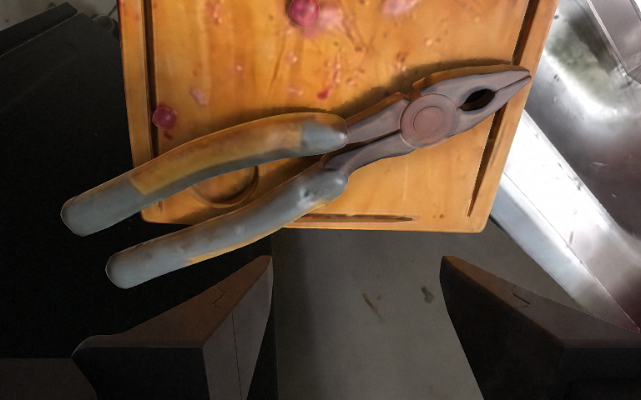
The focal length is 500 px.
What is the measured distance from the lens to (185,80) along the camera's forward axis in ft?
0.699

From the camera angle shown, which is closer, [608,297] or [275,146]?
[275,146]

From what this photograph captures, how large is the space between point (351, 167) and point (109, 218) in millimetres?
111

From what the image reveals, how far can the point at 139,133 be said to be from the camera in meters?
0.223

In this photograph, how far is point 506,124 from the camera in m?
0.238

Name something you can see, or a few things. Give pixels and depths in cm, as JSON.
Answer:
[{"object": "pliers", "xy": [133, 191], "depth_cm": 21.8}]

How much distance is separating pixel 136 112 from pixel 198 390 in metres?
0.145

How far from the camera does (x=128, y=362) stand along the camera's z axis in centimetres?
10.5

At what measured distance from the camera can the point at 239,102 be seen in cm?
22.0

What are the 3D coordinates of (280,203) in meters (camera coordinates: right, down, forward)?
(-0.019, 0.002, 0.230)

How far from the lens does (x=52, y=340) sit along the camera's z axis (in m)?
0.397

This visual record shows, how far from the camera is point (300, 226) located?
0.256 metres

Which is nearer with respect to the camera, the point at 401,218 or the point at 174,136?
the point at 174,136

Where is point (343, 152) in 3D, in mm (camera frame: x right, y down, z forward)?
(10, -21, 224)

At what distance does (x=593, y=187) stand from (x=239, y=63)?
296 mm

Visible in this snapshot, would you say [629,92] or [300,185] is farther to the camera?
[629,92]

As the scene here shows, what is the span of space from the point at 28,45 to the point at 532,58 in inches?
27.30

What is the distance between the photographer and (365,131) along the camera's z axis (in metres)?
0.219
